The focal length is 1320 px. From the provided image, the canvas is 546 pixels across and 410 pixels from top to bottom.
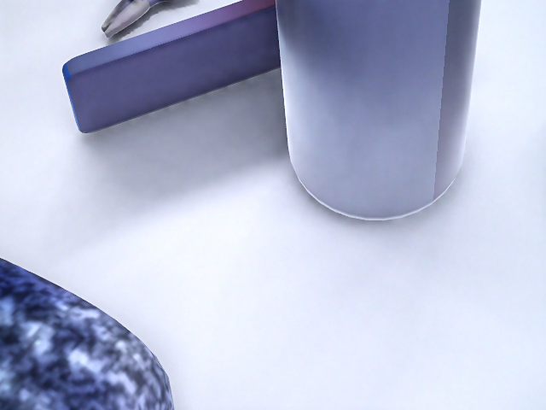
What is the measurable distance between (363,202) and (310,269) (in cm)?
3.6

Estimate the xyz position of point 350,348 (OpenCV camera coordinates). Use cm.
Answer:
(3.1, 5.8, 53.3)

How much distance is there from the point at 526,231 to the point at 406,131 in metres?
0.09

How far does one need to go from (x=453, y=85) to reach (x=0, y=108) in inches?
8.74

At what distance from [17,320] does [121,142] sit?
0.401 ft

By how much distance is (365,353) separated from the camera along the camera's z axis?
1.744 ft

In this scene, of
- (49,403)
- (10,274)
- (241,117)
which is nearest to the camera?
(49,403)

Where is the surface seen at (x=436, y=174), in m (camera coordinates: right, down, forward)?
(0.067, -0.012, 0.543)

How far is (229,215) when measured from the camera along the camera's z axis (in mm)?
570

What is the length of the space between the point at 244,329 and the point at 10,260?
0.11 meters

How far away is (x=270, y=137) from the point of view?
590 millimetres

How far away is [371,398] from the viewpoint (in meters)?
0.52

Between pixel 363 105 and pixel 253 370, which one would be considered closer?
pixel 363 105

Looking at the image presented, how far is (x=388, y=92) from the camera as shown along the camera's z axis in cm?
48.3

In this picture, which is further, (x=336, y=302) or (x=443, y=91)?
(x=336, y=302)

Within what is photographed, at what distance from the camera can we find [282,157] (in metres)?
0.58

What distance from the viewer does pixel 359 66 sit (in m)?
0.47

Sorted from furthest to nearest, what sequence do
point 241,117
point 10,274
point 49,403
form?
point 241,117 > point 10,274 > point 49,403

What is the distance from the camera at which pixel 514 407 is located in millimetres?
515

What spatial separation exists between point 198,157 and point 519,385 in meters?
0.17

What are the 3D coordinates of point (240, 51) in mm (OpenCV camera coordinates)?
(-14, -66, 568)

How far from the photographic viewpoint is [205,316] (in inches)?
21.44

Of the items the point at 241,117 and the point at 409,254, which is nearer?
the point at 409,254
